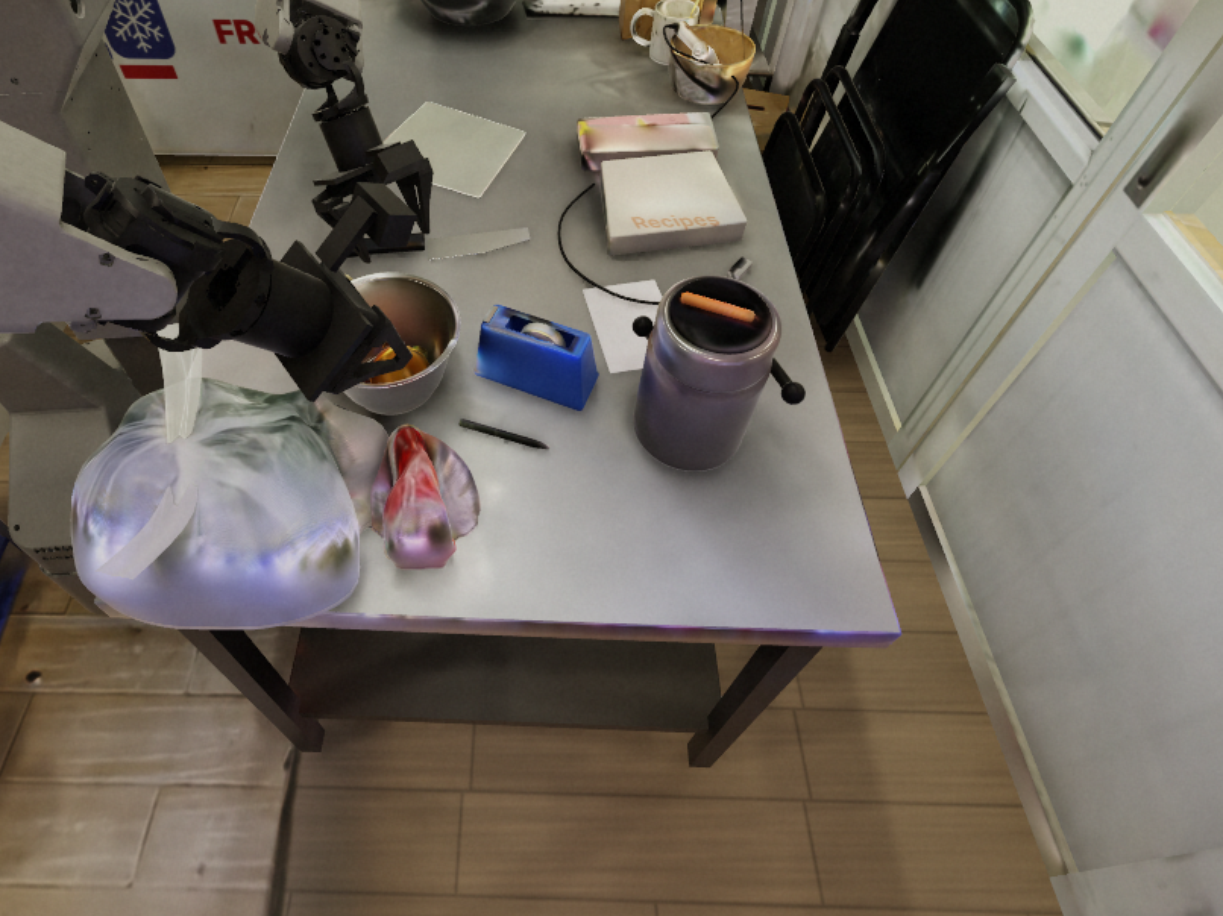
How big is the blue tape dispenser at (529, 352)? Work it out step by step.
True span ≈ 15.7 cm
Edge pixels: (479, 335), (597, 377)
Span in the image = √((597 − 479)² + (377 − 335)²) = 125 px
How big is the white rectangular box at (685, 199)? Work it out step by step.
True span ≈ 20.1 cm
Edge pixels: (602, 209), (734, 194)
Span in the image = √((734 − 602)² + (209 − 194)²) = 133 px
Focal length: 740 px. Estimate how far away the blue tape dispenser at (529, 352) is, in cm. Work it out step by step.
Depth = focal length × true span / span in the image = 740 × 15.7 / 125 = 92.9 cm
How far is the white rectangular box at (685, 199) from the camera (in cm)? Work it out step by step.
Depth = focal length × true span / span in the image = 740 × 20.1 / 133 = 111.8 cm
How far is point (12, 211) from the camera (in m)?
0.327
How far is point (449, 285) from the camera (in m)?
1.050
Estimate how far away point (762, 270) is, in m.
1.068
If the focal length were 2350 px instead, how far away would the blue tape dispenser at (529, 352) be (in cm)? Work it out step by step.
Depth = focal length × true span / span in the image = 2350 × 15.7 / 125 = 295.2 cm
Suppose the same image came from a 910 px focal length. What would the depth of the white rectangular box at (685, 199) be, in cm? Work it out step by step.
Depth = focal length × true span / span in the image = 910 × 20.1 / 133 = 137.5 cm
